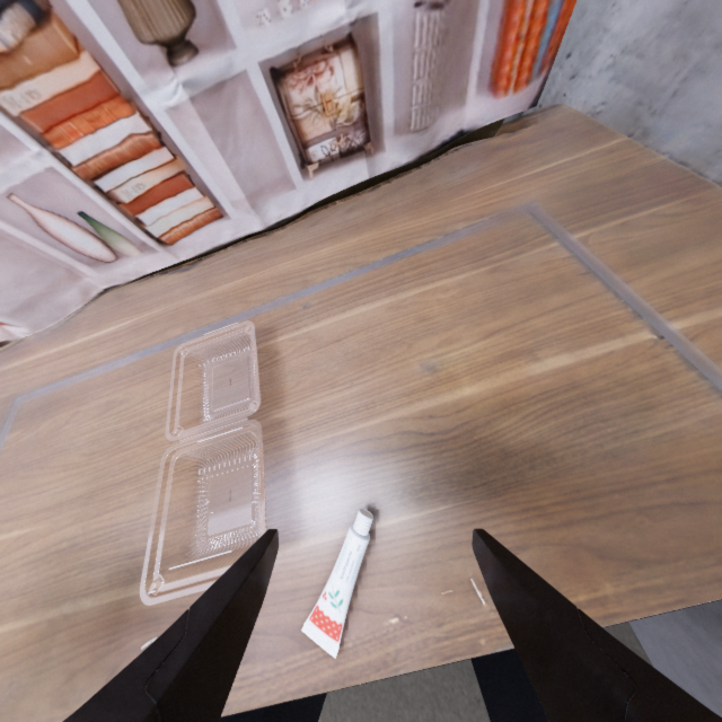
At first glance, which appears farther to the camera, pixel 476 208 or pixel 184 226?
pixel 184 226

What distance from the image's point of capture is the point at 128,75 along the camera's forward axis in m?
0.270

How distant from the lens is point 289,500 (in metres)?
0.260

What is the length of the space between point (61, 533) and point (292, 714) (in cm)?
53.7

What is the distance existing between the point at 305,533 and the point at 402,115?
65.4 centimetres

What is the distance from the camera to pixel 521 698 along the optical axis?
0.896 feet

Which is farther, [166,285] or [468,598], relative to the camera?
[166,285]

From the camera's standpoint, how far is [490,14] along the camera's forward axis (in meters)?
0.321

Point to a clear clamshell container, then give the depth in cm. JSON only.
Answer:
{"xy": [185, 503], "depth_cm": 26.6}

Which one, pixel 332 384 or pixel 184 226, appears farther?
pixel 184 226

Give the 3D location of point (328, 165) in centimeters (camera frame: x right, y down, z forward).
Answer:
(-6.2, -37.6, 40.5)

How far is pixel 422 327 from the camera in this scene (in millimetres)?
315

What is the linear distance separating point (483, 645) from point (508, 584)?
0.216 meters

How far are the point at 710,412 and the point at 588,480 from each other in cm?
14.5

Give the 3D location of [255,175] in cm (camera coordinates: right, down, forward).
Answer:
(-19.2, -33.9, 38.5)

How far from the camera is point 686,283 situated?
27.0cm

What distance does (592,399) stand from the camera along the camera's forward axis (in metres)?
0.241

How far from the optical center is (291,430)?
0.961 feet
